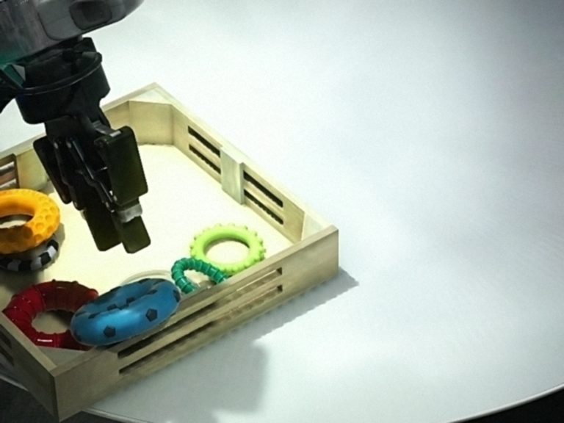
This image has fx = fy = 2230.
The scene depth at the blue ring near (98, 328) is 1.82 m.
From the lens, the yellow ring near (28, 235) is about 1.99 m away.
The scene depth at pixel (316, 170) is 2.10 m.
